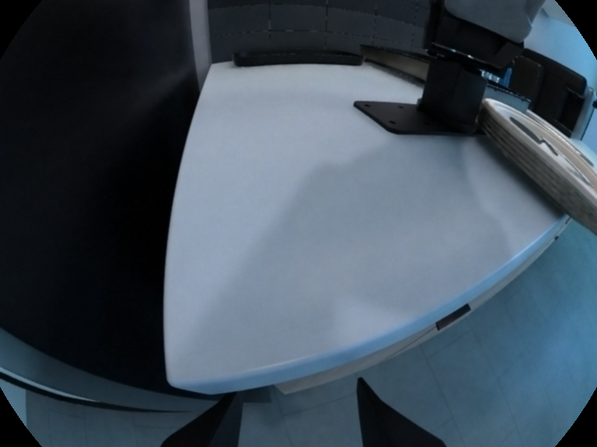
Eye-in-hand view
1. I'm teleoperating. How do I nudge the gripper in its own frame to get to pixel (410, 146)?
77 mm to the right, then 161 mm up, then 8 mm forward
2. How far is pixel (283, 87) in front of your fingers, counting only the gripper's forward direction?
101 mm
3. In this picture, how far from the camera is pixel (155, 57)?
173 mm
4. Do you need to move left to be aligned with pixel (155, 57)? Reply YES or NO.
YES
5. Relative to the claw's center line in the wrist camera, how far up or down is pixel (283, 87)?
272 mm up
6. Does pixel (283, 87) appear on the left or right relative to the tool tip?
left
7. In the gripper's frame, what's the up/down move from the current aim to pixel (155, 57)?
287 mm up
